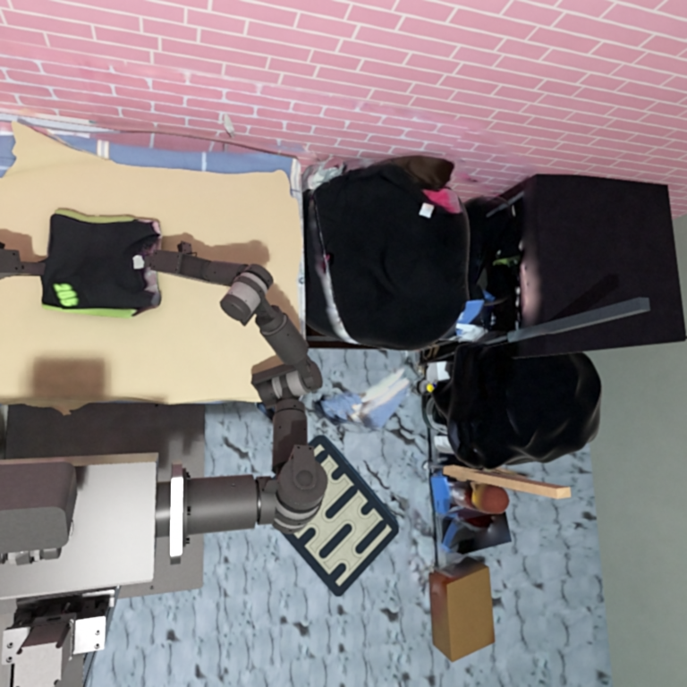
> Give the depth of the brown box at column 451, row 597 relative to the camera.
1.97 metres or so.
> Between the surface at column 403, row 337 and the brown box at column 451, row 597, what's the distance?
Straight line: 1.06 metres.
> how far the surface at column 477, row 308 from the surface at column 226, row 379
Just about 0.84 metres.
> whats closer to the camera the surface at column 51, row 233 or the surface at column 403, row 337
It's the surface at column 51, row 233.
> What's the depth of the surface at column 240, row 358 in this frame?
1.24 metres.
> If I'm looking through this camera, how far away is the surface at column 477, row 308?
Depth: 1.65 metres.
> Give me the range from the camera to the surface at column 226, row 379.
I'd estimate 1.23 metres.
